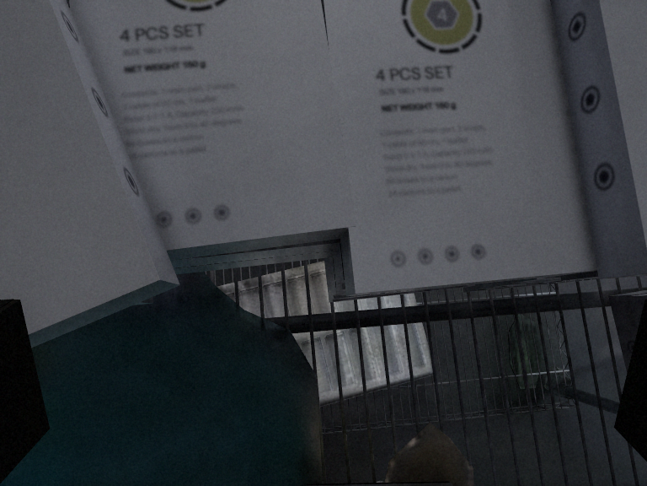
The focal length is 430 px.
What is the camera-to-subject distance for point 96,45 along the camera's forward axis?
0.628 feet

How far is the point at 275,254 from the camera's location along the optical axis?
230 mm

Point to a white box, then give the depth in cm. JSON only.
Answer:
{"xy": [437, 99], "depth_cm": 20.1}

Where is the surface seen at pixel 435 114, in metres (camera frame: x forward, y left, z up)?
(0.200, -0.052, 0.059)

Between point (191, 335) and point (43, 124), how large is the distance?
0.720 feet

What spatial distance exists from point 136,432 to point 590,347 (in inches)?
14.68

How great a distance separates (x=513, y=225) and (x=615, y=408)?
87.3 cm

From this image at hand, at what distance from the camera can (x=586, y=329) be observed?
14.56 inches

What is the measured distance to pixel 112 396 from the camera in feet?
1.082

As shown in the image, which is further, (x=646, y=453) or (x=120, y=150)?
(x=120, y=150)

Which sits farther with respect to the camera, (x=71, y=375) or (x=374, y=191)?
(x=71, y=375)

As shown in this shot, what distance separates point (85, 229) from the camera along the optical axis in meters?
0.150

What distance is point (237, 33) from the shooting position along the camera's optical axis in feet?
0.649

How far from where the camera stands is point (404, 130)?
0.197 metres

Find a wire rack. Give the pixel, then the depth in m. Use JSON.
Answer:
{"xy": [366, 318], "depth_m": 0.361}

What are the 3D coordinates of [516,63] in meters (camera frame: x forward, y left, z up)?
(0.207, -0.092, 0.086)

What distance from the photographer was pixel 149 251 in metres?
0.151

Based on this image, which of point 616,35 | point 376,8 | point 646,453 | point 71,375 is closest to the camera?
point 646,453

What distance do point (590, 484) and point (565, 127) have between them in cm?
30.6
